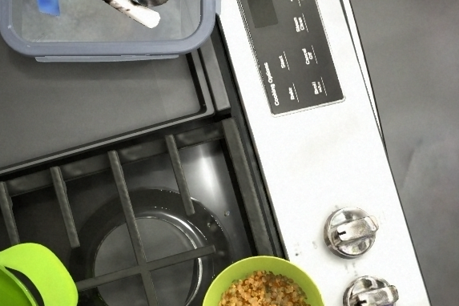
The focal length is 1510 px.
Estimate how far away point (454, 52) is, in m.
2.46
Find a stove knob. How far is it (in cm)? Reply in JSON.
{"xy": [340, 235], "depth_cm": 148.8}
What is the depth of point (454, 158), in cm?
244.7
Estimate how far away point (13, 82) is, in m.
1.51
